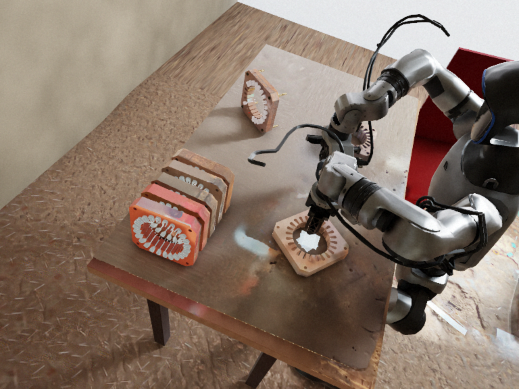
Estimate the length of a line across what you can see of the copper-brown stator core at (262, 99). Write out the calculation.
True size ≈ 13.5 cm
Edges: (258, 129), (266, 79)
Size in the image = √((266 − 258)² + (129 − 79)²) = 51 px
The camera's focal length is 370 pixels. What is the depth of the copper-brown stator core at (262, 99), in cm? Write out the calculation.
Distance = focal length × true size ÷ size in the image = 370 × 13.5 ÷ 51 = 97.9 cm
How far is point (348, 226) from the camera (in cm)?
55.7
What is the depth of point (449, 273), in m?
0.577
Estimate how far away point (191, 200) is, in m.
0.659
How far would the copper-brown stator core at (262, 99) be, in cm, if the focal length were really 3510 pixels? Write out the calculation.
Distance = focal length × true size ÷ size in the image = 3510 × 13.5 ÷ 51 = 929.1 cm
